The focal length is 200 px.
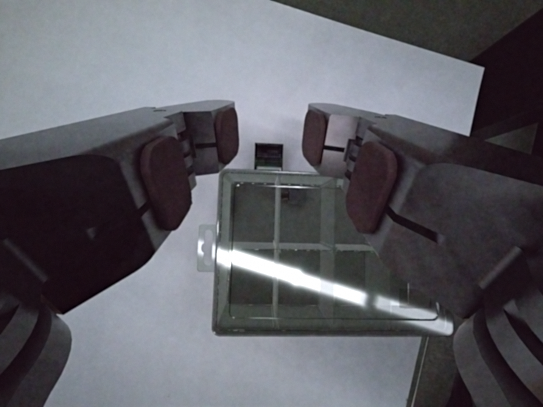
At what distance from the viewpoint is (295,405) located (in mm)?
198

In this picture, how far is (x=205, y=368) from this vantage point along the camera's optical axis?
7.69 inches

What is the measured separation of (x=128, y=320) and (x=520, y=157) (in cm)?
27.8

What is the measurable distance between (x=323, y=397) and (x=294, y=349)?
0.06 m

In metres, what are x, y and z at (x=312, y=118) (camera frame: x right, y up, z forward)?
(0.024, 0.050, 0.115)

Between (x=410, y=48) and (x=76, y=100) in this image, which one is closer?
(x=76, y=100)

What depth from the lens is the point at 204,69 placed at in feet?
0.69

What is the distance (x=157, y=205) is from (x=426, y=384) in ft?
4.48

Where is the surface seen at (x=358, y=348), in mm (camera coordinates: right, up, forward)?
(90, -150, 203)

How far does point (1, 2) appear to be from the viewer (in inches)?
8.03

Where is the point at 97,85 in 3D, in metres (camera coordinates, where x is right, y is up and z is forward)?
(-0.180, 0.123, 0.204)

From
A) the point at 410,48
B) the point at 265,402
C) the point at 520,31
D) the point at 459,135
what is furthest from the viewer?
the point at 520,31

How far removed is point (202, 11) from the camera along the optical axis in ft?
0.70

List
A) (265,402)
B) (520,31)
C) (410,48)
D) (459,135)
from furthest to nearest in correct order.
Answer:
(520,31) → (410,48) → (265,402) → (459,135)

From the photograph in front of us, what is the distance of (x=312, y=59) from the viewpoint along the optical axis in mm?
217

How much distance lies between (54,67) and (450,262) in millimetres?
345

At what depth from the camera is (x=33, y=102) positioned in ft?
0.66

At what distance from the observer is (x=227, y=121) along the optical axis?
11.0 cm

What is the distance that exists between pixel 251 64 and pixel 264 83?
24 millimetres

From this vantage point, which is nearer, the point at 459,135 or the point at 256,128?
the point at 459,135

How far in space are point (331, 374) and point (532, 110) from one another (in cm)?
51.3

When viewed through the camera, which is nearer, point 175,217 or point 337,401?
point 175,217

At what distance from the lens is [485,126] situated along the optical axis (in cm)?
38.4
